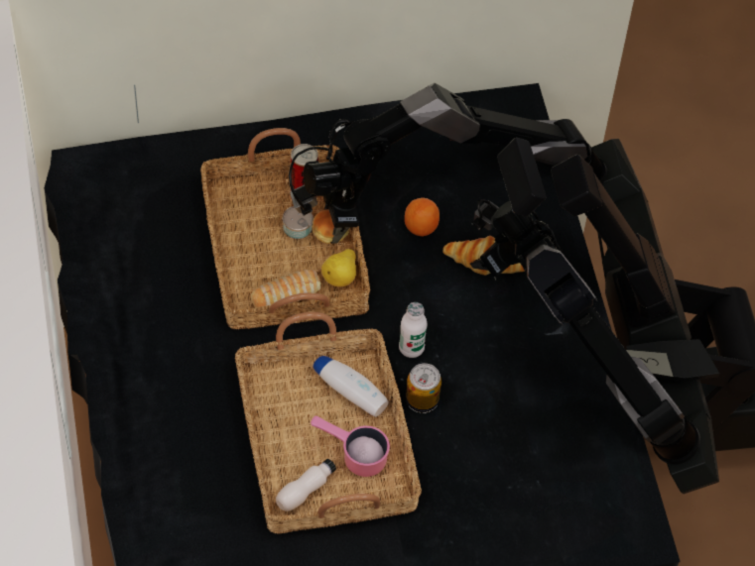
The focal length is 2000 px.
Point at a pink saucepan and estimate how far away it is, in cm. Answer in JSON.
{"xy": [340, 432], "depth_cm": 368.9}
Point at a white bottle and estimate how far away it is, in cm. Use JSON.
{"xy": [329, 369], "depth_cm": 377.9}
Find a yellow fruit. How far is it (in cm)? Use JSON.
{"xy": [335, 266], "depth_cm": 387.6}
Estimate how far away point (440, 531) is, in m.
3.653
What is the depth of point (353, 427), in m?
3.763
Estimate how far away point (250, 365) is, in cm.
383.2
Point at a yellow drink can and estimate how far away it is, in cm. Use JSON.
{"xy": [420, 377], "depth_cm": 372.8}
